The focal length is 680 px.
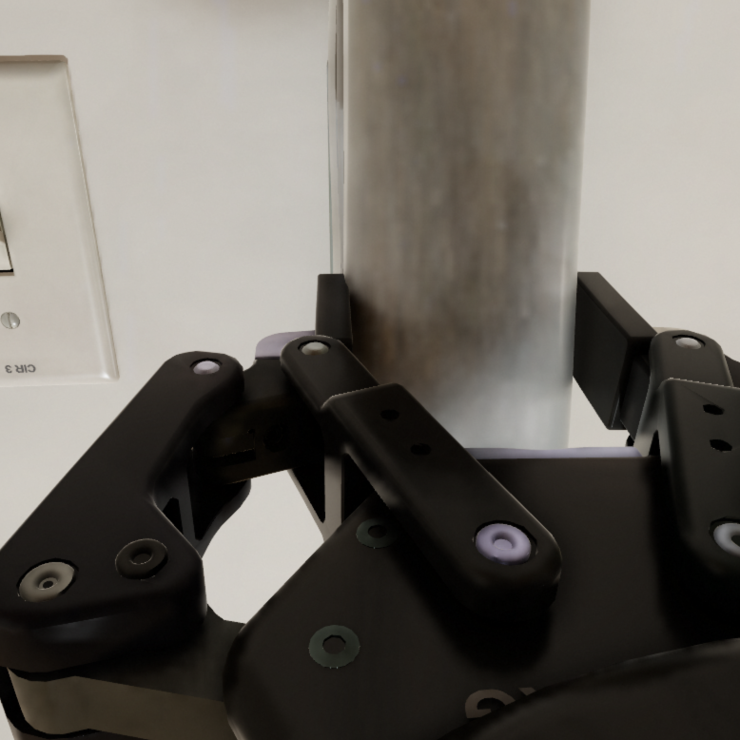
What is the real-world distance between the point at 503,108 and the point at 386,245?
1.34 inches

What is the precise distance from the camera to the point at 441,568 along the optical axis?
0.245ft

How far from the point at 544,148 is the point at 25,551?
0.11m

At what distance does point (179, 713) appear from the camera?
0.07m

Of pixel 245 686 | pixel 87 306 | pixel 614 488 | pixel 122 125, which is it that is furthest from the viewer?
pixel 87 306

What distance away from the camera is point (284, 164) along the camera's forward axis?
23.5 centimetres

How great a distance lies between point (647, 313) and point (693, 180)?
0.05 meters

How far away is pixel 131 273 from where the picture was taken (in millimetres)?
247

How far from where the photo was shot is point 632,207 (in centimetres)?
25.4

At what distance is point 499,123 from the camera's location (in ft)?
0.43

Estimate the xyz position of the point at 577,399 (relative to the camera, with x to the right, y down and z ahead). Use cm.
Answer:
(8.6, 1.2, 28.9)

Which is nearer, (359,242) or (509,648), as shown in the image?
(509,648)

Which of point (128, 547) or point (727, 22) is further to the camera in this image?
point (727, 22)

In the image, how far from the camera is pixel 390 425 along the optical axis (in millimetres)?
92

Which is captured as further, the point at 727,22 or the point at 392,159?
the point at 727,22

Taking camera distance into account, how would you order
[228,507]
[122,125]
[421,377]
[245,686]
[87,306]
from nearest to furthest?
[245,686] < [228,507] < [421,377] < [122,125] < [87,306]

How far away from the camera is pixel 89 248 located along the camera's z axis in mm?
238

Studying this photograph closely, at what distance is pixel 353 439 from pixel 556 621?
1.32 inches

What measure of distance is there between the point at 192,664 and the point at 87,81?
8.05 inches

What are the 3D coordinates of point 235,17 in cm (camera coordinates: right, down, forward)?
(-4.3, -11.2, 21.4)

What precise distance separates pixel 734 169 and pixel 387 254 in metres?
0.18

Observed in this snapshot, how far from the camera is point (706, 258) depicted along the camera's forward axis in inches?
10.45

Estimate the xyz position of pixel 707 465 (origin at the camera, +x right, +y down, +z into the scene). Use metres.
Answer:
(0.041, 0.012, 0.086)
